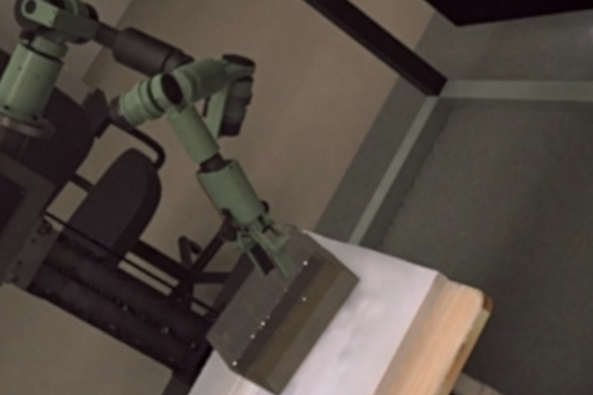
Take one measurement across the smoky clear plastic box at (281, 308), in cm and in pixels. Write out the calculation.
True size ~ 23.7 cm
Edges: (237, 374), (324, 248)
Apparent size = sqrt((324 - 237)**2 + (374 - 248)**2) = 153 px
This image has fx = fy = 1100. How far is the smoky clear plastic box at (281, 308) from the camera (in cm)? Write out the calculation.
Distance from the camera = focal length * true size / apparent size = 1100 * 23.7 / 153 = 170.4 cm
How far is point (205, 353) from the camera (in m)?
2.569
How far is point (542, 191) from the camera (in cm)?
258.0
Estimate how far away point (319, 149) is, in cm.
356.8
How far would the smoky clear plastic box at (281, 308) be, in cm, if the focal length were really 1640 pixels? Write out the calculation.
Distance from the camera = focal length * true size / apparent size = 1640 * 23.7 / 153 = 254.0 cm
